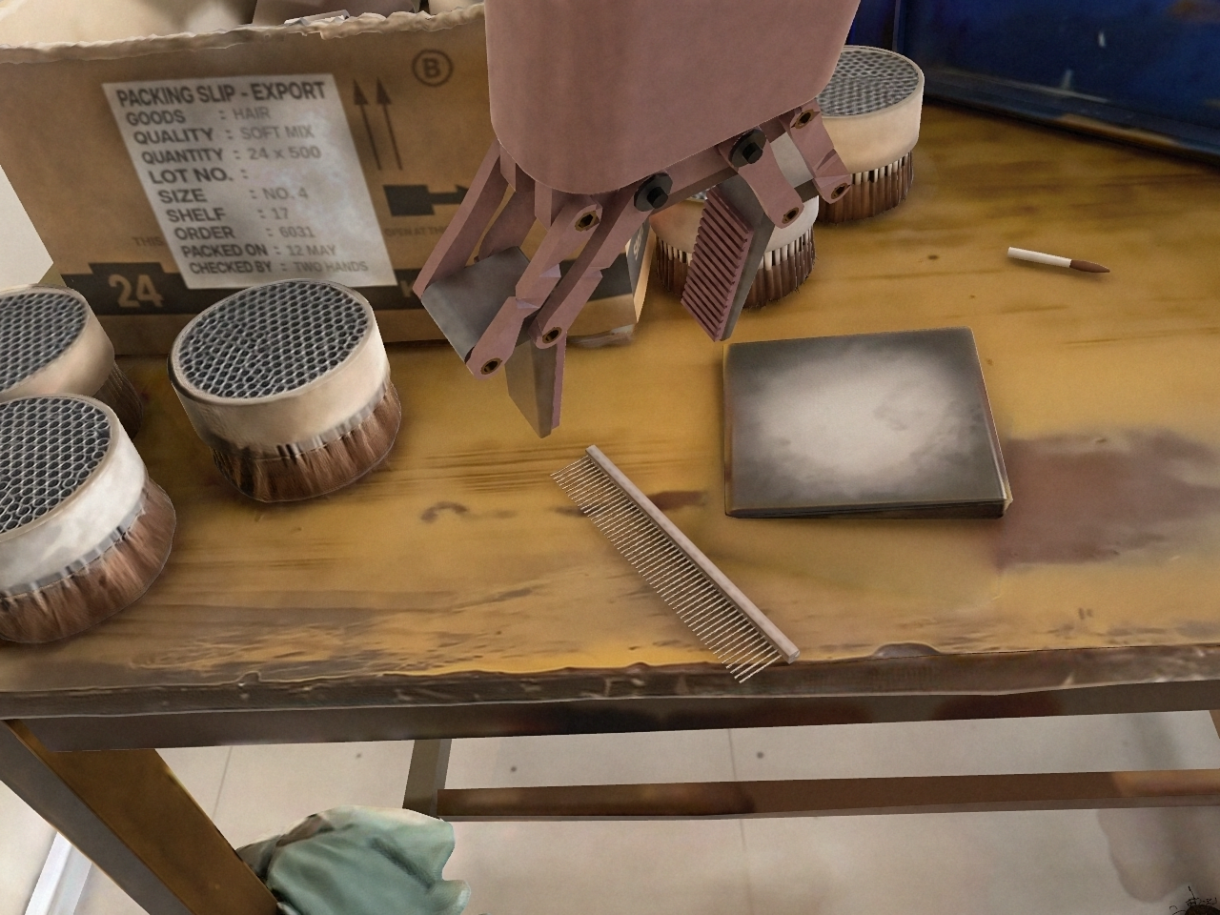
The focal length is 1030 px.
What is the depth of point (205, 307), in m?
0.490
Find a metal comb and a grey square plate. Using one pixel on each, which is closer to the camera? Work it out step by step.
Metal comb: pixel (765, 624), depth ≈ 35.7 cm
Grey square plate: pixel (790, 424), depth ≈ 42.6 cm
Compare the depths: 35.7 < 42.6
Answer: metal comb
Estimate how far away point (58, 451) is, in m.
0.384
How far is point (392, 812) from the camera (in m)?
0.740
